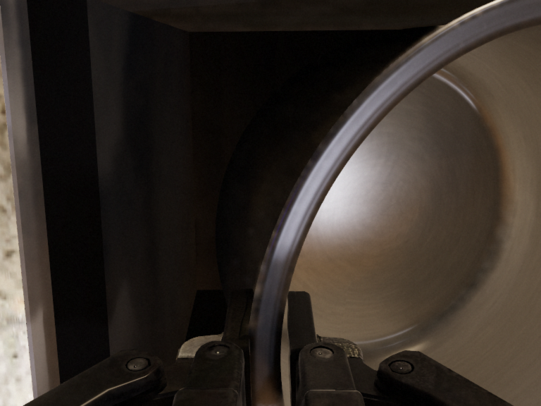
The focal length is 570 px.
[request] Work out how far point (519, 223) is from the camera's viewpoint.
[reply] approx. 12.2 inches
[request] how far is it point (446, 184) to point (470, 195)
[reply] approx. 0.7 inches
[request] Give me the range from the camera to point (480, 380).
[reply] approx. 11.2 inches
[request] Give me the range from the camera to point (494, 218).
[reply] approx. 12.4 inches
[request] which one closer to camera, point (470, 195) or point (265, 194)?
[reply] point (265, 194)
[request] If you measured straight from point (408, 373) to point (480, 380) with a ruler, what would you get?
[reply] approx. 7.1 inches
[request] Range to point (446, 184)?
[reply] approx. 11.8 inches
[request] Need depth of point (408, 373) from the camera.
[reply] approx. 5.1 inches
